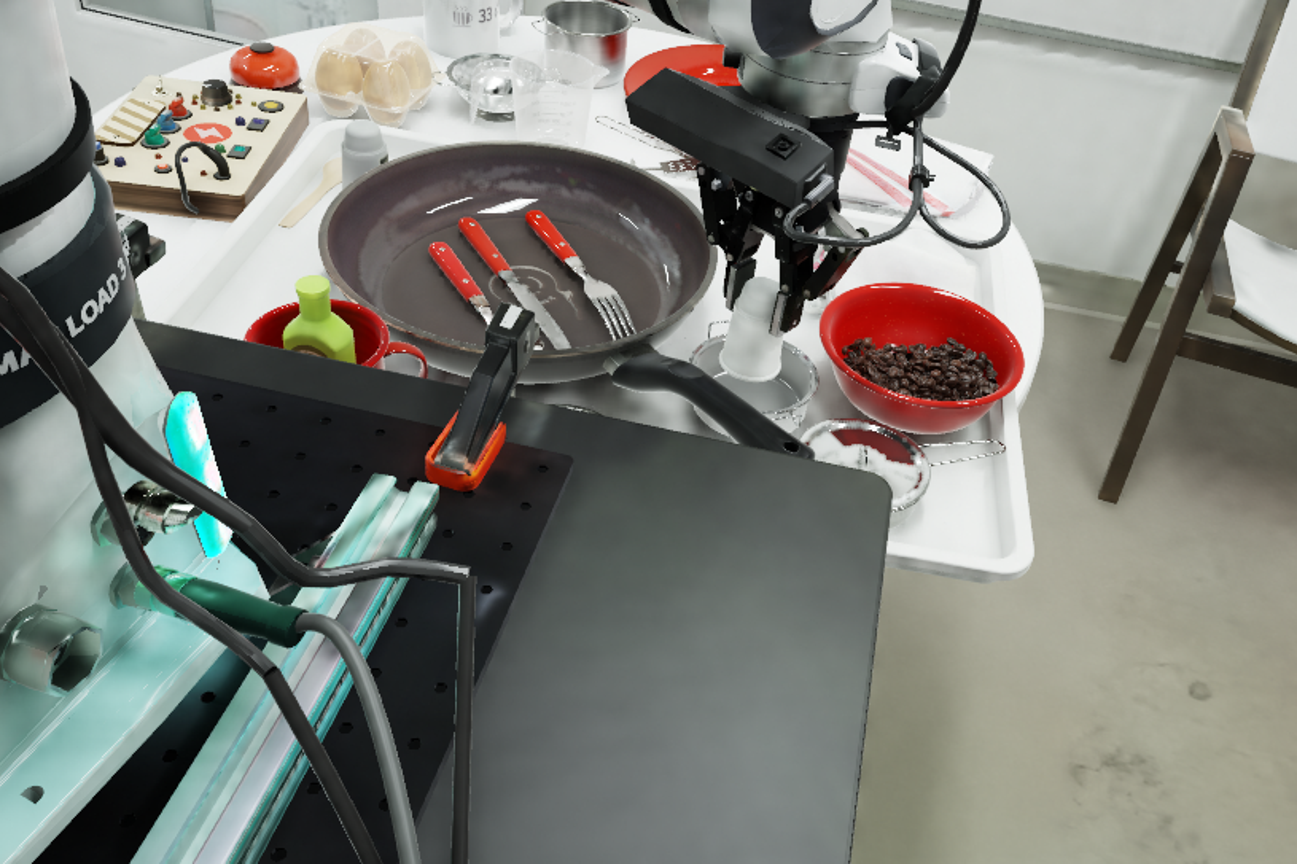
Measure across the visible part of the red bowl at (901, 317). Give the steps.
Actual size ≈ 15.5 cm
Opposite edges: (819, 325), (1011, 390)
Size in pixels = sqrt((1011 - 819)^2 + (390 - 325)^2) = 203 px
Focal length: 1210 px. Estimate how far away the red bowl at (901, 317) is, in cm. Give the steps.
Distance = focal length * actual size / size in pixels = 1210 * 15.5 / 203 = 92.4 cm
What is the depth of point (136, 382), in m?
0.373
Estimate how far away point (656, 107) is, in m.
0.711
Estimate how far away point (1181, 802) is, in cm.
160.5
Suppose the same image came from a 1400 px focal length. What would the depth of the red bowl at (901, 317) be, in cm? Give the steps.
Distance = focal length * actual size / size in pixels = 1400 * 15.5 / 203 = 106.9 cm
